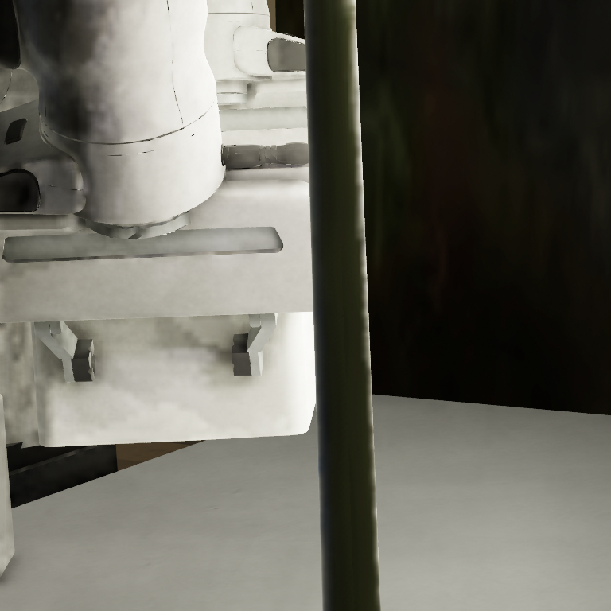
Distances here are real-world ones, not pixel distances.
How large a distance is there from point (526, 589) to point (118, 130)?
51.6 centimetres

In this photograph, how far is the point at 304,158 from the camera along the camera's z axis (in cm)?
106.7

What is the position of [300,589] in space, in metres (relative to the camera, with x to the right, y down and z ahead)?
(-0.003, 0.188, 1.422)

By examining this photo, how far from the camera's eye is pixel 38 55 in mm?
1019

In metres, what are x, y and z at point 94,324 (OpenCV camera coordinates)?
(-0.114, 0.010, 1.158)

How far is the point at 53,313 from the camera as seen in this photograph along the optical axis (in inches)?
43.73

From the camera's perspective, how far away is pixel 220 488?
66.95 inches

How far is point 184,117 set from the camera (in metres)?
1.028

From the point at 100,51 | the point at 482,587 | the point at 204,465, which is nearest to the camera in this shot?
the point at 100,51

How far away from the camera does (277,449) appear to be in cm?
182.6

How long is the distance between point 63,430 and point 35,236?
5.16 inches

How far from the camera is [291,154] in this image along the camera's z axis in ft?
3.498

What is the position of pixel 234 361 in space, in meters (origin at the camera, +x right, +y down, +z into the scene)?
(-0.038, 0.030, 1.135)

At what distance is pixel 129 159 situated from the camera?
1.027 m

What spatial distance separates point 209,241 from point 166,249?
0.023 metres

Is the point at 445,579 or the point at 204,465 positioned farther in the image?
the point at 204,465

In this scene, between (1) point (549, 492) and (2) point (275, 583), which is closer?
(2) point (275, 583)

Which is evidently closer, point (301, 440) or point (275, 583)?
point (275, 583)

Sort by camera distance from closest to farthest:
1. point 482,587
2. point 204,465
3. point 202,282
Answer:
1. point 202,282
2. point 482,587
3. point 204,465

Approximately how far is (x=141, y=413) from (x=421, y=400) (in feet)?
2.780

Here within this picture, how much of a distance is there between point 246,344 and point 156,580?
369mm

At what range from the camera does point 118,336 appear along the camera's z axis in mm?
1158

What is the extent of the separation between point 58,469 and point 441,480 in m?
0.352
